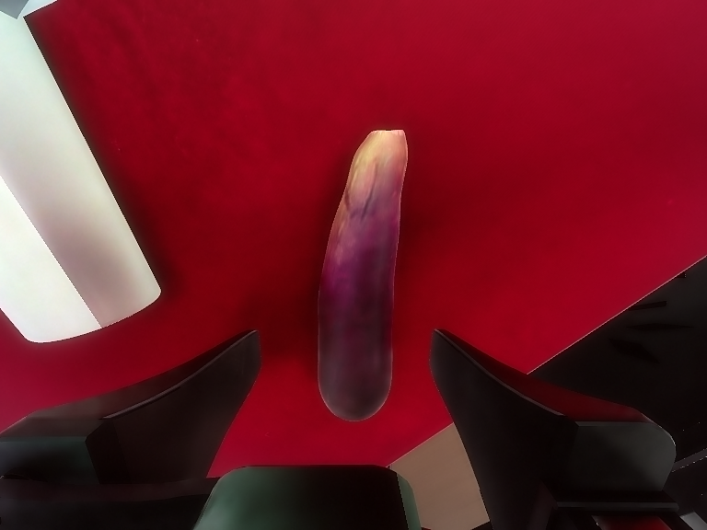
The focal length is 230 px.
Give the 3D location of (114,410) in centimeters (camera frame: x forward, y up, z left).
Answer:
(5.0, -3.2, 5.3)

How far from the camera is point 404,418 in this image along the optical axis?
18.7cm

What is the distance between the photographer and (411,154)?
113 millimetres

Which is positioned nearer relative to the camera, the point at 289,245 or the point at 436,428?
the point at 289,245

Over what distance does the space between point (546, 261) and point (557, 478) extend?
0.123 m

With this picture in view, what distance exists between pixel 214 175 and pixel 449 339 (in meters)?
0.138

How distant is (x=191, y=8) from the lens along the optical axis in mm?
92

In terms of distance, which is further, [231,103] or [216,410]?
[231,103]

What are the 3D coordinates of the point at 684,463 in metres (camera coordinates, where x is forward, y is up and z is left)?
(0.175, -0.153, -0.255)

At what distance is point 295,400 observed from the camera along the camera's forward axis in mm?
178

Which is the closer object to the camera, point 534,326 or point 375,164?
point 375,164

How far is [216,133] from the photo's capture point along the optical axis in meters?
0.109

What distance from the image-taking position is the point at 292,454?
0.667ft

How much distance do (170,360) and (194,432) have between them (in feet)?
0.399

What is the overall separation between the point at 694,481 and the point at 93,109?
439mm

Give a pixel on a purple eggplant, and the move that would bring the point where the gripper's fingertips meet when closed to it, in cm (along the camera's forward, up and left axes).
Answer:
(357, 266), offset (-2.0, 4.0, -0.6)

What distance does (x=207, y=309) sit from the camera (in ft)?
0.478

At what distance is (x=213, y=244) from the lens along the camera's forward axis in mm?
129
